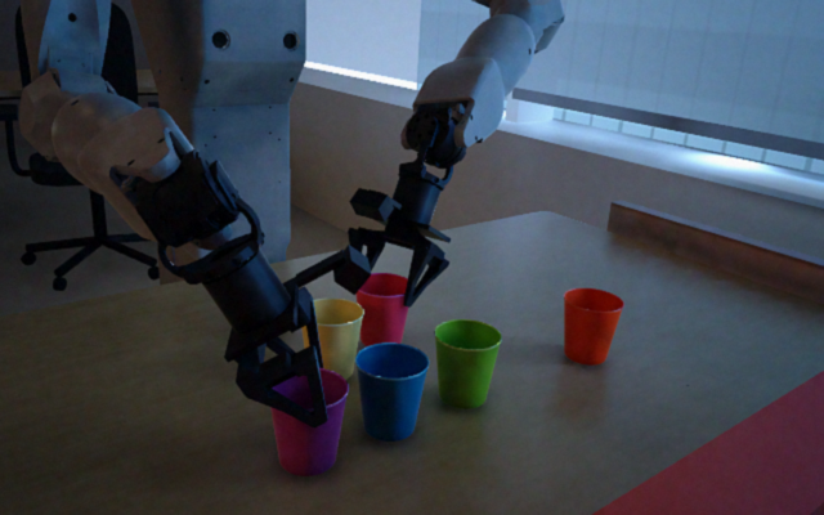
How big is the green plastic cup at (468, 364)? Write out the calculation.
Physical span ≈ 10.3 cm
Opposite edges: (468, 319), (468, 409)
Span in the image = 409 - 319 = 90 px
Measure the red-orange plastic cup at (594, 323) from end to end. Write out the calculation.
Physical span ≈ 10.3 cm
Opposite edges: (594, 288), (594, 365)
Span in the image = 365 - 288 = 77 px
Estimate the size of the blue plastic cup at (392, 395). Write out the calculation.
Physical span ≈ 10.3 cm
Opposite edges: (392, 342), (392, 441)
Span in the image = 441 - 342 = 99 px
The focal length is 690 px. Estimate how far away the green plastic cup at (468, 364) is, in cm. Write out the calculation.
Distance = focal length × physical span / span in the image = 690 × 10.3 / 90 = 79.0 cm
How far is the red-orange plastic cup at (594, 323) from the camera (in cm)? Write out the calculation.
Distance = focal length × physical span / span in the image = 690 × 10.3 / 77 = 92.3 cm
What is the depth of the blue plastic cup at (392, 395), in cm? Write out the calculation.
Distance = focal length × physical span / span in the image = 690 × 10.3 / 99 = 71.8 cm
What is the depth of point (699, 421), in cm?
78.0
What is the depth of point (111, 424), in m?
0.714
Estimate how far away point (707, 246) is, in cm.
127.9
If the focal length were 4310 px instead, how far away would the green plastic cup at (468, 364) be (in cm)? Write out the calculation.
Distance = focal length × physical span / span in the image = 4310 × 10.3 / 90 = 493.3 cm
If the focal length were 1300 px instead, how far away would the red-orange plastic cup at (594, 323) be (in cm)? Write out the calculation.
Distance = focal length × physical span / span in the image = 1300 × 10.3 / 77 = 173.9 cm
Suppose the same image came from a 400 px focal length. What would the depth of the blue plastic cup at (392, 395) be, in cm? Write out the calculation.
Distance = focal length × physical span / span in the image = 400 × 10.3 / 99 = 41.6 cm
